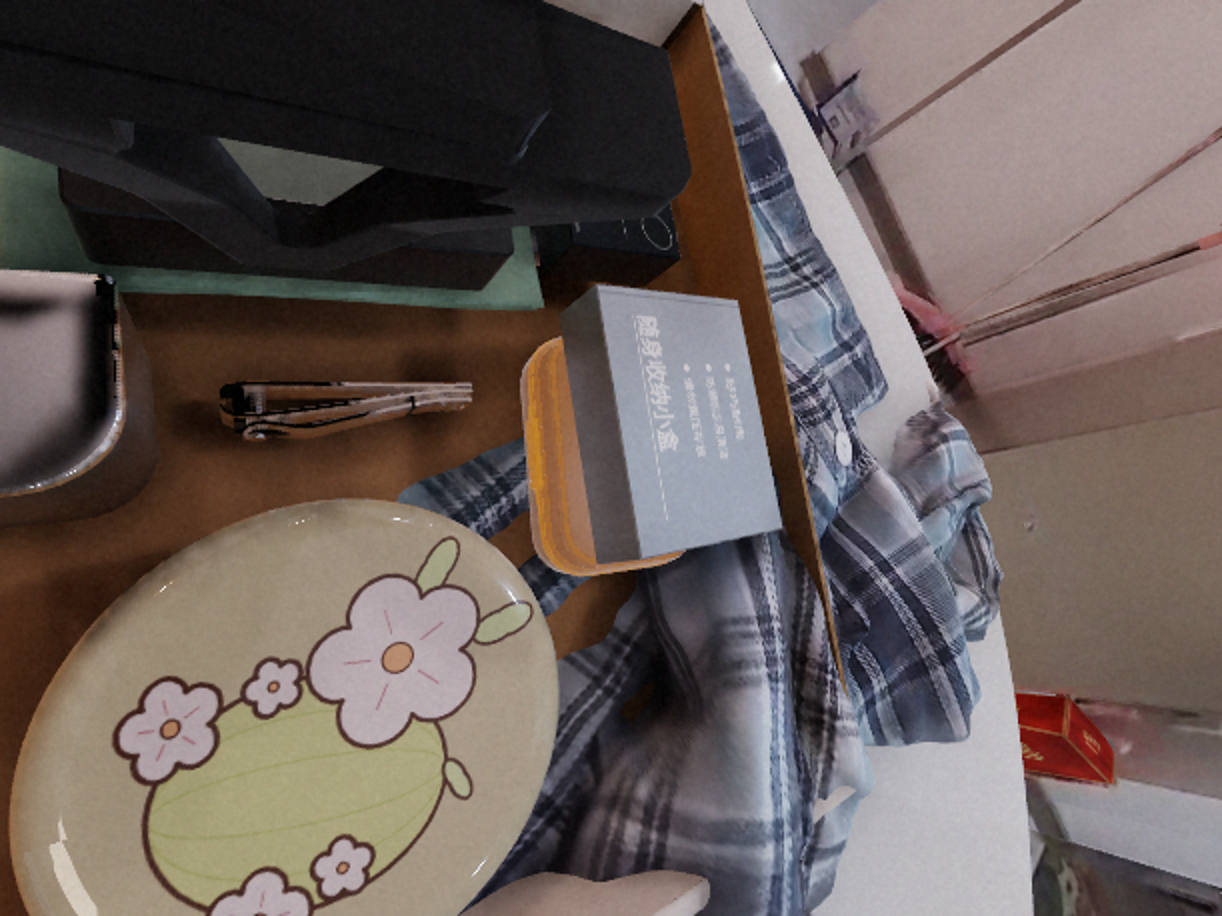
**Question:** What width must the gripper clear to close on the small gray box located at (631, 349) (inches)?
**Answer:** 2.0 in

**Question:** What is the depth value of the small gray box located at (631, 349) (inches)?
**Answer:** 5.8 in

